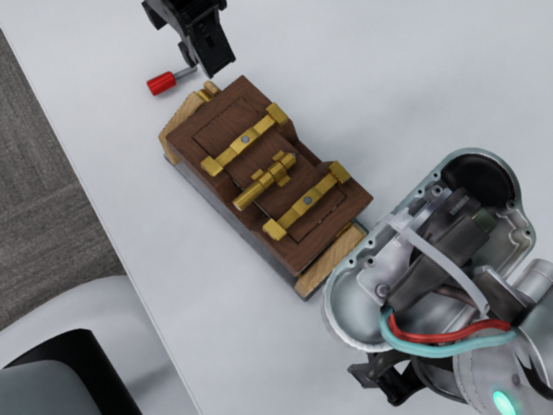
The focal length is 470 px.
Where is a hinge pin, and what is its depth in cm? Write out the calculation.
Location: (258, 186)
Edge pixels: (236, 207), (261, 184)
Apparent span = sqrt((261 - 236)^2 + (207 - 184)^2) = 34 px
Real span: about 2.7 cm
Distance from the camera = focal length * real span / apparent span = 470 * 2.7 / 34 = 37.3 cm
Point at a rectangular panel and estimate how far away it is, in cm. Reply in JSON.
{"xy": [255, 142], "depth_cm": 39.3}
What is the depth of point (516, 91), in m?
0.515
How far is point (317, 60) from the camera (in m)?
0.515
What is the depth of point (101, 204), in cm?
45.4
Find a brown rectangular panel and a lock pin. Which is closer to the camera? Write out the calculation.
Brown rectangular panel: pixel (293, 193), depth: about 38.3 cm
Lock pin: pixel (157, 85), depth: about 47.9 cm
Depths: 38.3 < 47.9
Closer to the camera: brown rectangular panel
